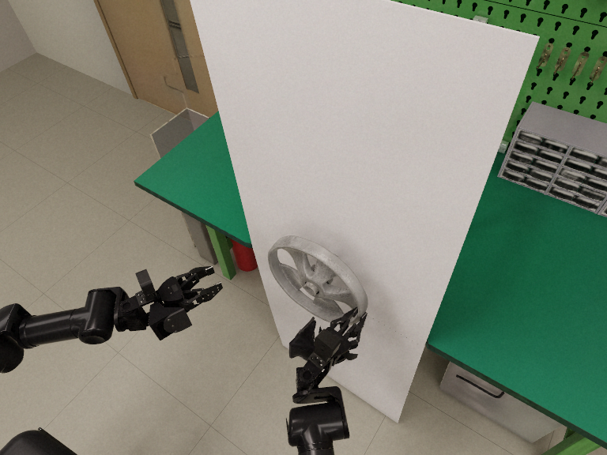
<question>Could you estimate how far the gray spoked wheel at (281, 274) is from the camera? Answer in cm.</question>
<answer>about 125 cm</answer>
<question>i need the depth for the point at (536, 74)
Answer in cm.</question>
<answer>about 143 cm</answer>
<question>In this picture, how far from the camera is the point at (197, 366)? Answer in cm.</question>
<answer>about 209 cm</answer>
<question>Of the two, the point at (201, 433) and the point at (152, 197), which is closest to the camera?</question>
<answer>the point at (201, 433)</answer>
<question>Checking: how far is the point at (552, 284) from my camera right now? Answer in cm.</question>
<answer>about 131 cm</answer>
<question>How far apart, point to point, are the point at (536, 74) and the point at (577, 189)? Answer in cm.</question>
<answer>about 39 cm</answer>
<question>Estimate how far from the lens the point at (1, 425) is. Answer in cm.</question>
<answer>about 197 cm</answer>
